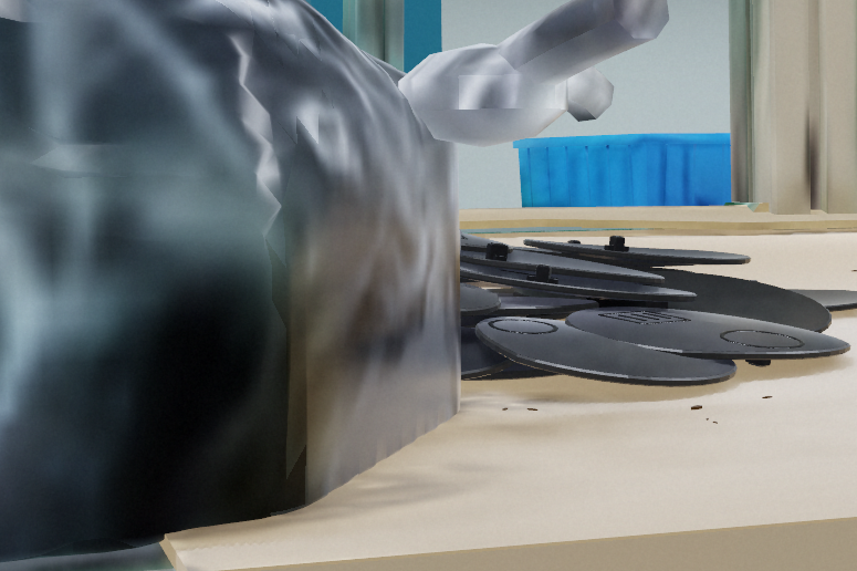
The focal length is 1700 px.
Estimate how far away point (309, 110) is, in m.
0.236
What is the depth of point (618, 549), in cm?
20.7
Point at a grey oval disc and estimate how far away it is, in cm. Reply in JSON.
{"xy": [652, 332], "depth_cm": 36.2}
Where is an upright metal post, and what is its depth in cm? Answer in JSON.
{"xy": [769, 21], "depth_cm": 67.8}
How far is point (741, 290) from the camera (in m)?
0.449
